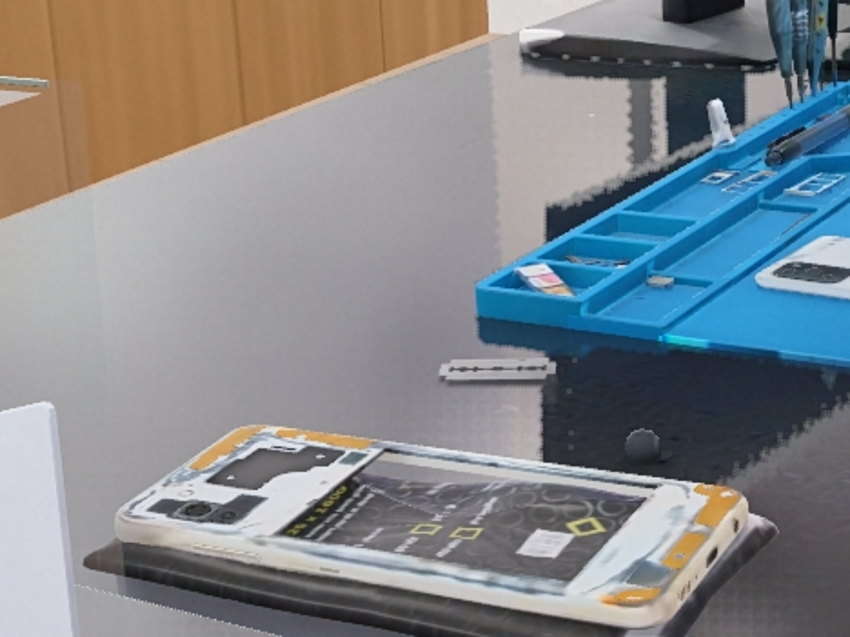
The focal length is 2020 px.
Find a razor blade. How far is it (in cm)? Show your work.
Position in the image: (533, 360)
Endpoints: (439, 370), (555, 367)
Size in the image = sqrt((555 - 439)**2 + (370 - 367)**2) = 116 px
Actual size ~ 4.3 cm
Depth = focal length * actual size / size in the image = 2020 * 4.3 / 116 = 74.9 cm
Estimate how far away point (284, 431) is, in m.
0.610
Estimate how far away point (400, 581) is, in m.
0.517
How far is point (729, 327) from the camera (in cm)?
77.3
